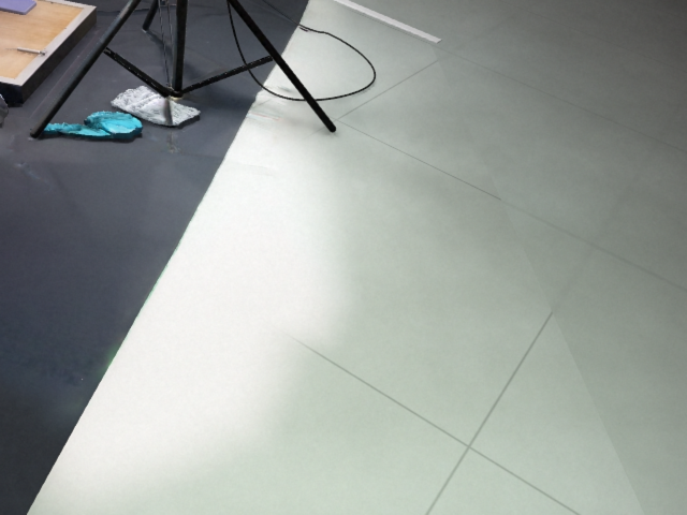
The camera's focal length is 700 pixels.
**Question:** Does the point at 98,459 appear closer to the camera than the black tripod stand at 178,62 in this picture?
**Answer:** Yes.

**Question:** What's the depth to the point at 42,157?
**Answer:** Approx. 1.23 m.

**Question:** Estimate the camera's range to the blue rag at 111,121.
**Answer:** Approx. 1.33 m.

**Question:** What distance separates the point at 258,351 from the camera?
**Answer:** Approx. 0.98 m.

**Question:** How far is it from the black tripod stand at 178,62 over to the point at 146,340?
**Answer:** Approx. 0.70 m.

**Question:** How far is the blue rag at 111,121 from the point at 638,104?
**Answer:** Approx. 1.40 m.

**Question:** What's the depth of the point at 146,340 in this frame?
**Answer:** Approx. 0.96 m.

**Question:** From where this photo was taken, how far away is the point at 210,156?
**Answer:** Approx. 1.34 m.

